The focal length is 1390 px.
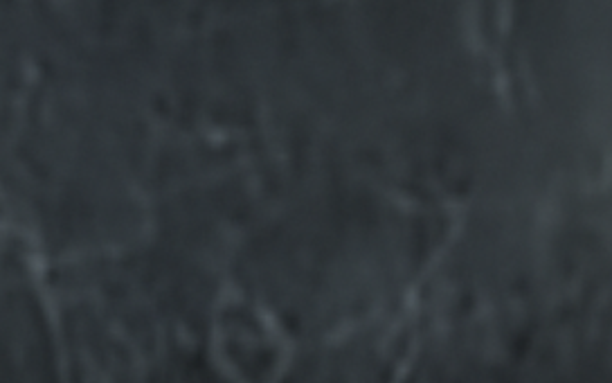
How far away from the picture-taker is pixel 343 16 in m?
0.10

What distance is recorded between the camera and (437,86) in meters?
0.10

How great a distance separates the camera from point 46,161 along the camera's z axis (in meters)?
0.10

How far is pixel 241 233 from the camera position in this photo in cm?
10.1

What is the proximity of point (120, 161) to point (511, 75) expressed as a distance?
0.094 ft

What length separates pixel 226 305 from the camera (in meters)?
0.10

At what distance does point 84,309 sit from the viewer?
10.3 centimetres

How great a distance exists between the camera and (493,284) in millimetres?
100

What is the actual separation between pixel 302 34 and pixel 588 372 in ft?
0.10

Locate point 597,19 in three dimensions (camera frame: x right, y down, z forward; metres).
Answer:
(0.020, -0.012, 0.096)

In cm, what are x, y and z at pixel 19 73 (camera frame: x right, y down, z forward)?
(-2.0, -0.8, 10.0)

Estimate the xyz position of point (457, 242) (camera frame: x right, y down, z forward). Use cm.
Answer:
(1.1, 0.4, 10.0)

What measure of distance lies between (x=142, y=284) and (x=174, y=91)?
0.57 inches

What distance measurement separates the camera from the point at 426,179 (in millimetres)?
99

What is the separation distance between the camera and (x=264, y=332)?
4.03 inches
